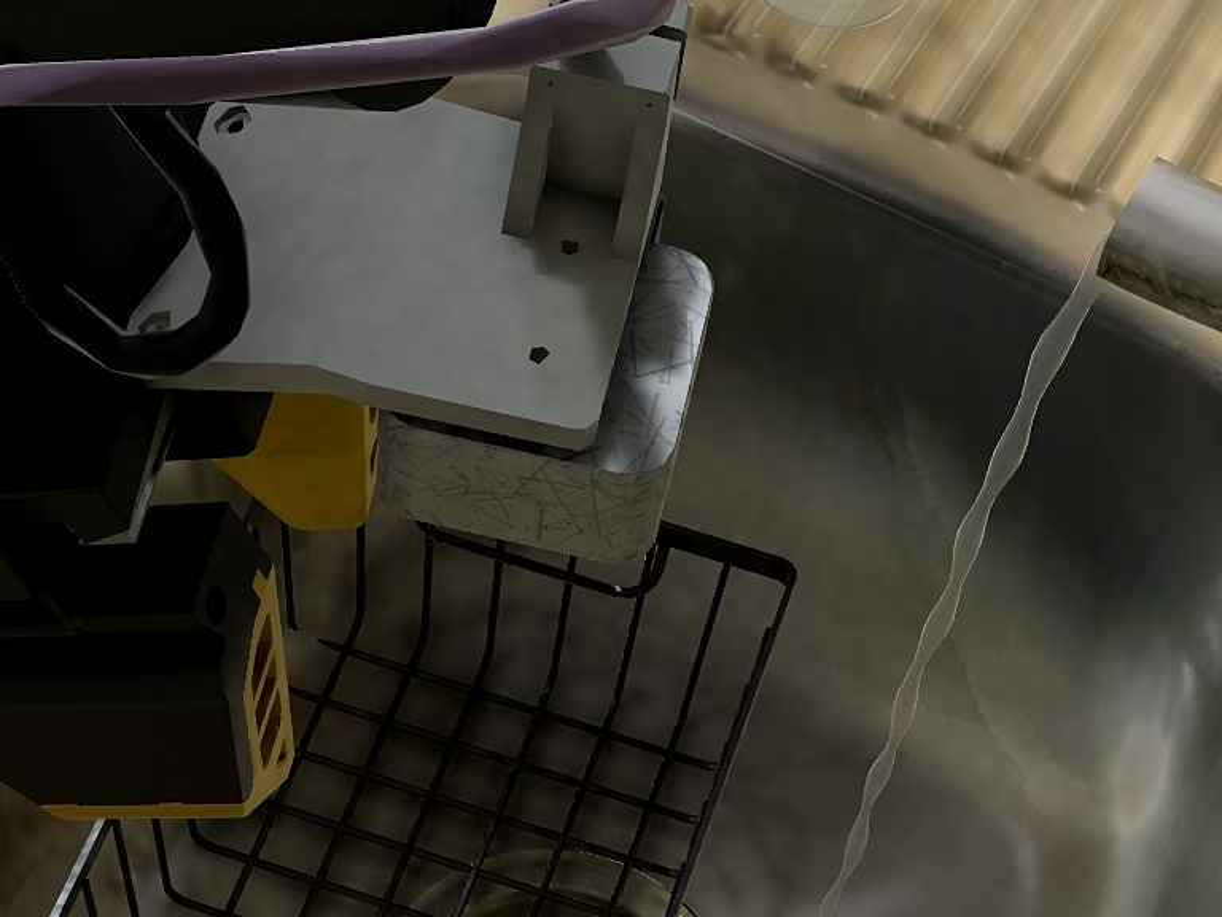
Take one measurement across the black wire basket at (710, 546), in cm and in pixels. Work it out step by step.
Real size ~ 10.9 cm
Edge pixels: (474, 541), (474, 886)
Size in pixels = 886 - 541 = 345 px
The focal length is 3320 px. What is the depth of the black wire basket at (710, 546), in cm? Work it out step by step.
Depth = focal length * real size / size in pixels = 3320 * 10.9 / 345 = 104.9 cm
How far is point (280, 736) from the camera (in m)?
0.527
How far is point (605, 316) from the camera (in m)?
0.461
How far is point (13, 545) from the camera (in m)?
0.470
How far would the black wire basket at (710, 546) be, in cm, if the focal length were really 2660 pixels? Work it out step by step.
Depth = focal length * real size / size in pixels = 2660 * 10.9 / 345 = 84.0 cm
